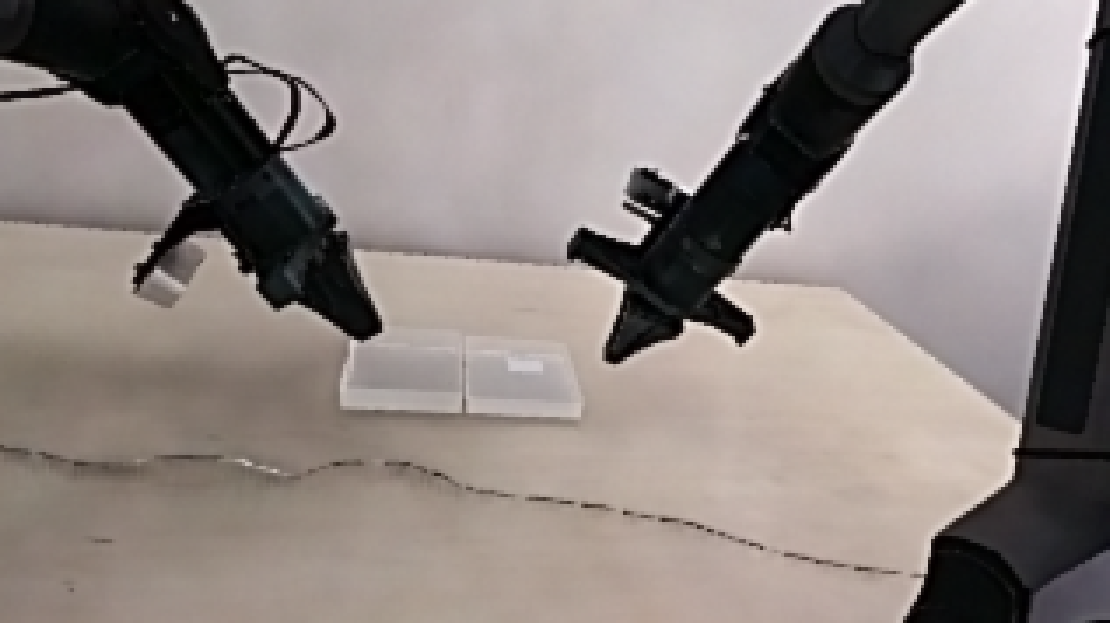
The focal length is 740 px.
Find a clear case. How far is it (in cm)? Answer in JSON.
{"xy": [505, 386], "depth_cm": 62.0}
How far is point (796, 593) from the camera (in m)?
0.465
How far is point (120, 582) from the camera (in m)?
0.378
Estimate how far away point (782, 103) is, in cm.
44.3
